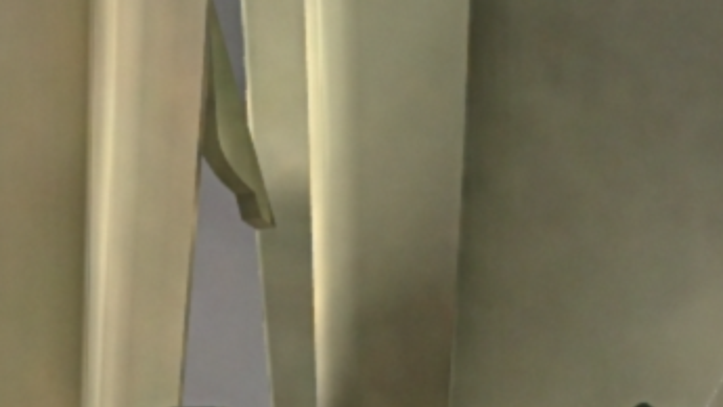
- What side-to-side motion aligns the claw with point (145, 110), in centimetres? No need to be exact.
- 2 centimetres left
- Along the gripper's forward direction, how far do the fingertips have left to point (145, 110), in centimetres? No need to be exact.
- ~1 centimetre
